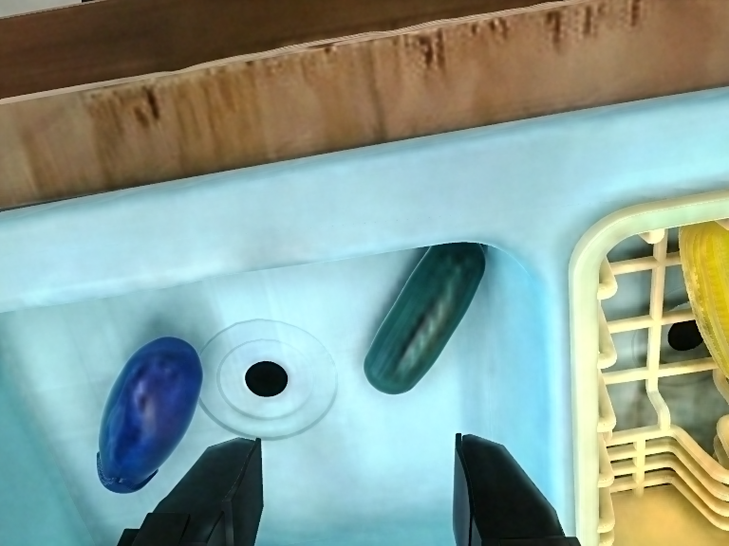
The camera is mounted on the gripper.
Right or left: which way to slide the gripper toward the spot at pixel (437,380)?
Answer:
That's right.
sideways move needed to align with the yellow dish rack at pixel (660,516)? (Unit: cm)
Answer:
Roughly 12.4 centimeters to the right for the yellow dish rack at pixel (660,516).
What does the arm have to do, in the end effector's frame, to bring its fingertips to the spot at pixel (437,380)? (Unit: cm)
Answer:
Using the gripper's own axes, the move from the fingertips to the spot at pixel (437,380) is 3.2 centimeters to the right, 1.9 centimeters down and 10.3 centimeters forward.
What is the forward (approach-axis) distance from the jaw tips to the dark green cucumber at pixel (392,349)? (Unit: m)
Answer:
Approximately 0.074 meters.
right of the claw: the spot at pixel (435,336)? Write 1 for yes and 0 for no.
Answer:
1
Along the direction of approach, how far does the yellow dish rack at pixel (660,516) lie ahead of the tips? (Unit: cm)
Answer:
8.5 centimeters ahead.
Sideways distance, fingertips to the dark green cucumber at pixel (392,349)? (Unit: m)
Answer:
For the dark green cucumber at pixel (392,349): 0.012 meters to the right.
